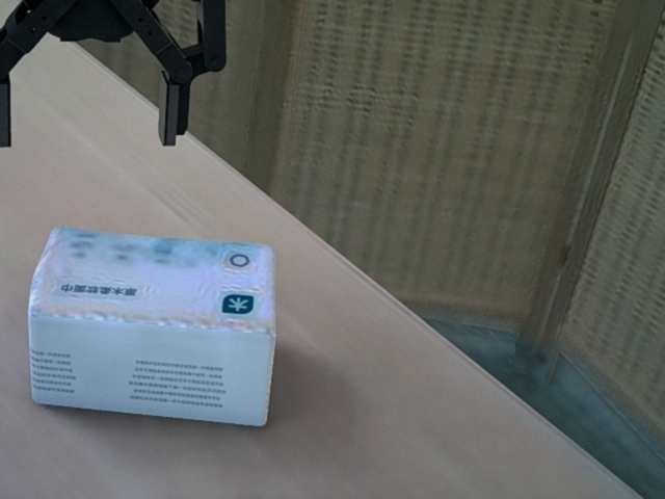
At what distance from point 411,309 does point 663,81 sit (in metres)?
0.552

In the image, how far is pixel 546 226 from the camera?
1897 mm

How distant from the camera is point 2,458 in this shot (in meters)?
0.772

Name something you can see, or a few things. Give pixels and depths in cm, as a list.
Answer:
- white tissue pack (87, 343): 77.8 cm

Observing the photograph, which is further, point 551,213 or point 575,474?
point 551,213

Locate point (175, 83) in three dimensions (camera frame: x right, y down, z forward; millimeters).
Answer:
(-85, -90, 708)

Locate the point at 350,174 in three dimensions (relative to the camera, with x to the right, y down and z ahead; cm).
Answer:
(2.6, -11.0, 190.5)

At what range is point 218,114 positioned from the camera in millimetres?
1812

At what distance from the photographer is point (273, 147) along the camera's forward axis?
1898 millimetres

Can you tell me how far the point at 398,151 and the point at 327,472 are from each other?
1110 millimetres

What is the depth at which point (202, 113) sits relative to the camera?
70.54 inches

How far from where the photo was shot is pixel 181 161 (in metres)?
1.052

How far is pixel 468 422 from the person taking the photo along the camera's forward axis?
85.0 centimetres

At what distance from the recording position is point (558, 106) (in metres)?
1.784

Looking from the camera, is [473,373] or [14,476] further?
[473,373]

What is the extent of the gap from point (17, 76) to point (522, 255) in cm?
99.2

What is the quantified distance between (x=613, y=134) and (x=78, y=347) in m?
1.148

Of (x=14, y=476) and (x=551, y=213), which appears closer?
(x=14, y=476)
